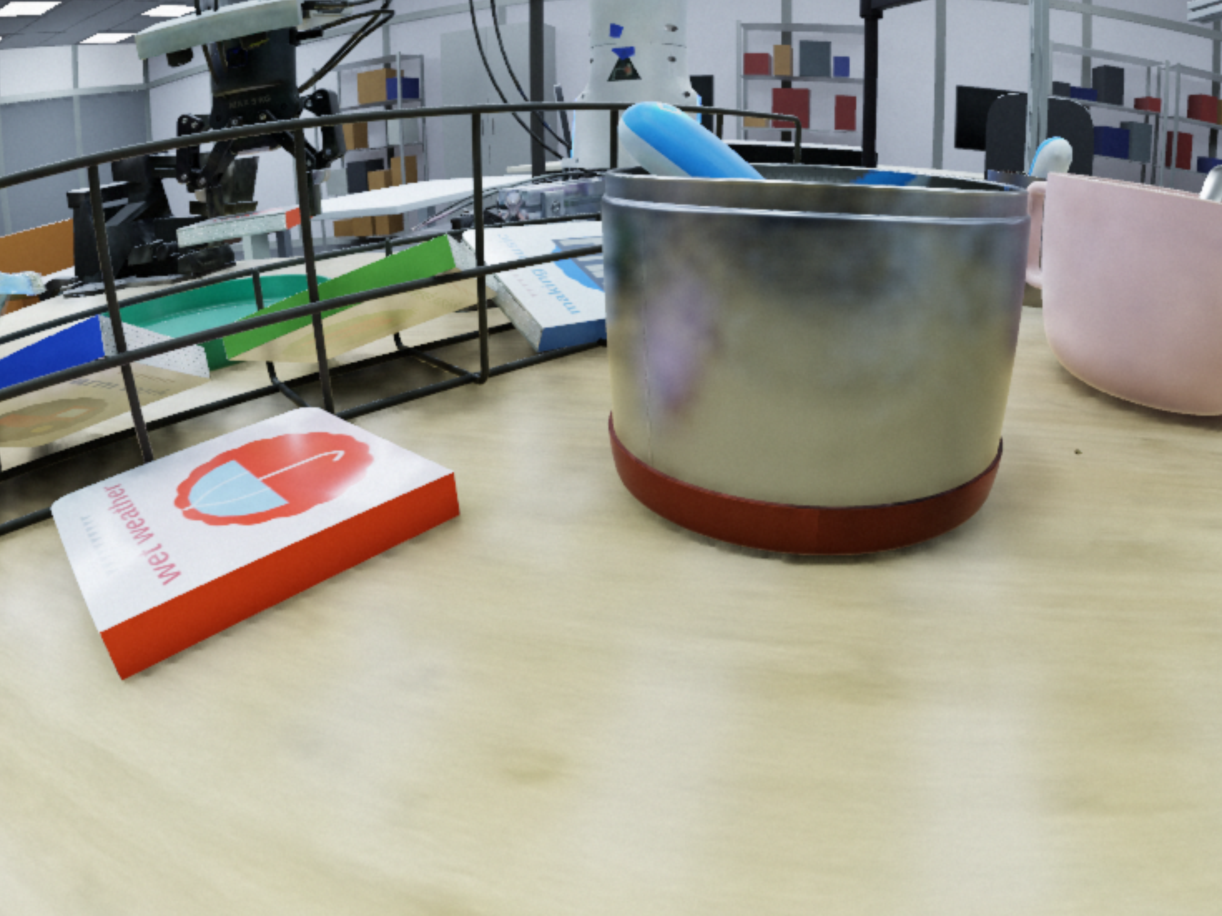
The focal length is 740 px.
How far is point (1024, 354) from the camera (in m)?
0.34
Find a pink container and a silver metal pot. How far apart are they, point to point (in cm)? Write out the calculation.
Pink container: pixel (1156, 306), depth ≈ 23.5 cm
Silver metal pot: pixel (785, 426), depth ≈ 15.9 cm
Offset in the image plane ≈ 16.1 cm
Depth offset = 23.5 - 15.9 = 7.6 cm
Total distance = √(offset in the image plane² + depth offset²) = √(16.1² + 7.6²) = 17.8 cm
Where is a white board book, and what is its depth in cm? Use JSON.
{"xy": [205, 502], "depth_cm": 16.8}
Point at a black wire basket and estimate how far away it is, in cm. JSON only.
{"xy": [100, 230], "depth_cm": 15.9}
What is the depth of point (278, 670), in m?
0.13
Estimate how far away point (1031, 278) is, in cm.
34.9
